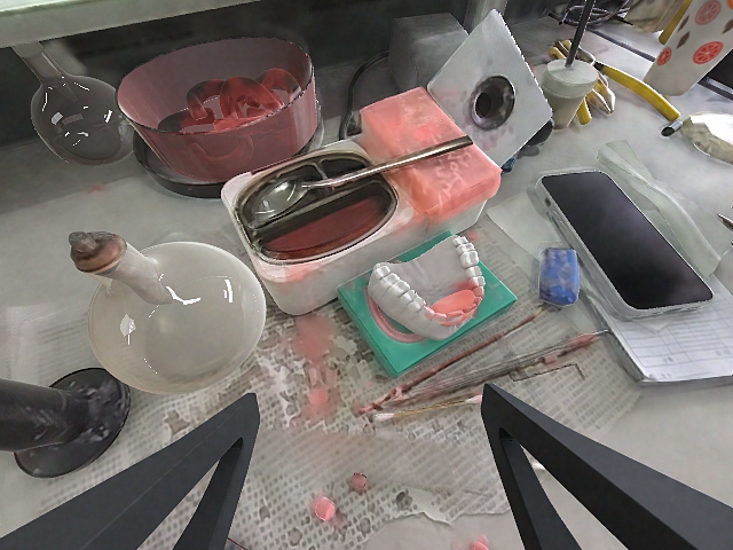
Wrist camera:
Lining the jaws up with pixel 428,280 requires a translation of 0.042 m to the right and 0.009 m up.
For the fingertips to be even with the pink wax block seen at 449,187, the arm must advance 0.130 m.
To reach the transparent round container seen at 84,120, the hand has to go left.
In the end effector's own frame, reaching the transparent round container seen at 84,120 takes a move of 0.264 m to the left, 0.123 m up and 0.218 m forward.
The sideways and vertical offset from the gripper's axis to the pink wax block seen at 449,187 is 0.058 m to the right and 0.069 m up.
